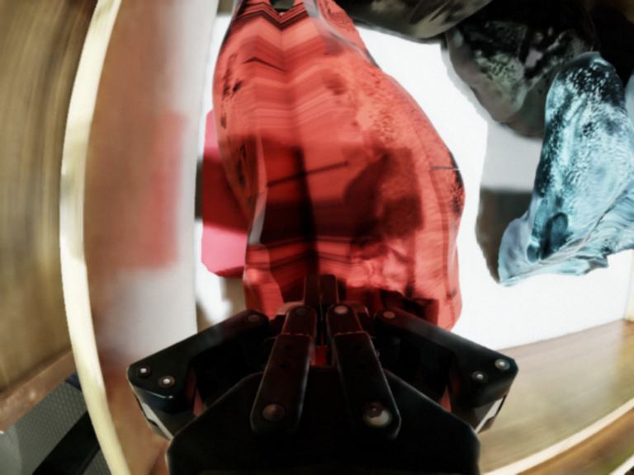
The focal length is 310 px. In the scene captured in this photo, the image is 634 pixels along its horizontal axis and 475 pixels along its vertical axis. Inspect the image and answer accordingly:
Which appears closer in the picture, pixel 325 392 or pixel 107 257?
pixel 325 392

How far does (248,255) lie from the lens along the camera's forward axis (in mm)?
148

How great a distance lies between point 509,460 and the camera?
119 mm

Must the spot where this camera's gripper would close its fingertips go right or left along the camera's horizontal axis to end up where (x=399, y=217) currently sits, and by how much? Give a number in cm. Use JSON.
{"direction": "right", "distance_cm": 3.7}

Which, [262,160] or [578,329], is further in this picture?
[578,329]

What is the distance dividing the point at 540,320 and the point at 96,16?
1.394 ft

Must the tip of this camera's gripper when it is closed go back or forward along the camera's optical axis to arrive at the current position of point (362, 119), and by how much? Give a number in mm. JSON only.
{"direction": "back", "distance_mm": 19}

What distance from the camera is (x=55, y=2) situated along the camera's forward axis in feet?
0.41

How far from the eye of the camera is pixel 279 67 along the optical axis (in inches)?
6.35

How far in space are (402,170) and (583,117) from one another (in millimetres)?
136

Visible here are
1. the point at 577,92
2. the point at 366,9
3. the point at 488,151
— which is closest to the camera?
the point at 577,92

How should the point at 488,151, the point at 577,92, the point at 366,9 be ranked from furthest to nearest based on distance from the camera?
the point at 488,151, the point at 366,9, the point at 577,92

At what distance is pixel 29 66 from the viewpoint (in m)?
0.12

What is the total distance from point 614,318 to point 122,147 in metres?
0.57

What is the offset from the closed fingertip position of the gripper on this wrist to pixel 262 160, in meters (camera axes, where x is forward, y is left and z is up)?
(-0.024, 0.028, 0.064)

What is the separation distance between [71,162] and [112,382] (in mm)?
84

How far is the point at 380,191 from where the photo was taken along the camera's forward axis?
0.14m

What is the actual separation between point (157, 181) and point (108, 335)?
0.279 feet

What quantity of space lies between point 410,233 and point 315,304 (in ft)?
0.18

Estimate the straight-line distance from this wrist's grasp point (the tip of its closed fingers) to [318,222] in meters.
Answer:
0.04

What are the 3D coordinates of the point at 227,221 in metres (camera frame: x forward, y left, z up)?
(0.219, 0.065, 0.012)

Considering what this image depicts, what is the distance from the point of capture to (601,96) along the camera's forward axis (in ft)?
0.41

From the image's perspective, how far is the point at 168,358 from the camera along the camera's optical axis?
0.09 m

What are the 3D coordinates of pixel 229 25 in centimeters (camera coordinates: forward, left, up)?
(15.4, 5.2, 12.8)

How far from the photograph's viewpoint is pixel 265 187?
147 mm

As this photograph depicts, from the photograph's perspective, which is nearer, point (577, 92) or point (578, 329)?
point (577, 92)

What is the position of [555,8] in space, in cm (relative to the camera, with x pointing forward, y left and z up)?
(14.7, -18.6, 17.9)
